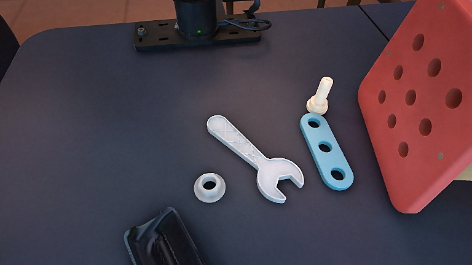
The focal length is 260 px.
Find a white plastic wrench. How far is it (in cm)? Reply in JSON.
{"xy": [266, 183], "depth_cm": 27.1}
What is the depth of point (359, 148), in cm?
30.7
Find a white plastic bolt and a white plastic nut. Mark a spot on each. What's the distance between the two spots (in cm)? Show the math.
White plastic bolt: at (314, 104), depth ≈ 32.6 cm
White plastic nut: at (199, 188), depth ≈ 26.2 cm
Difference across the image ≈ 16.3 cm
Depth difference = 32.6 − 26.2 = 6.4 cm
Total distance = √(difference across the image² + depth difference²) = √(16.3² + 6.4²) = 17.5 cm
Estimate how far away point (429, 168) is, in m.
0.214
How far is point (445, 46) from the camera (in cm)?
20.4
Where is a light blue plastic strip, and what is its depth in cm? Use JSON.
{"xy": [313, 136], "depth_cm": 30.6}
